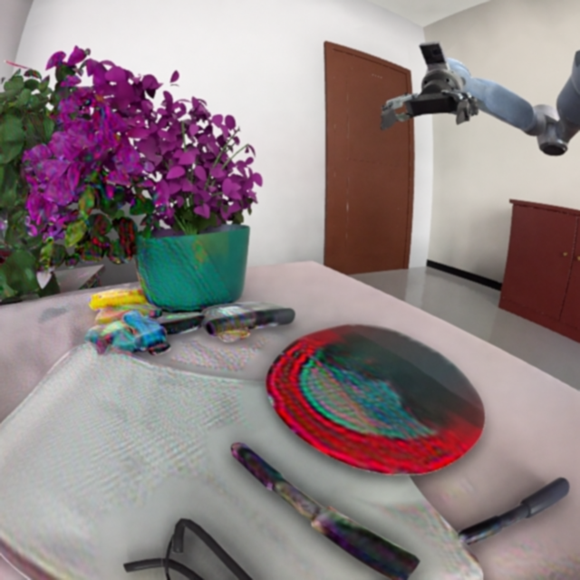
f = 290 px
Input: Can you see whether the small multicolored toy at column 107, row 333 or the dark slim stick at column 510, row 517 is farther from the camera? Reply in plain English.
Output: That's the small multicolored toy.
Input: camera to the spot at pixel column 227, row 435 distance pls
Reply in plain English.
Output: 15.8 cm, roughly.
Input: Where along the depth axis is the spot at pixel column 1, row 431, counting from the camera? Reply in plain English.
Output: The depth is 11.2 cm.
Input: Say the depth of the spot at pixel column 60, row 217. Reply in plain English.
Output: About 21.0 cm.
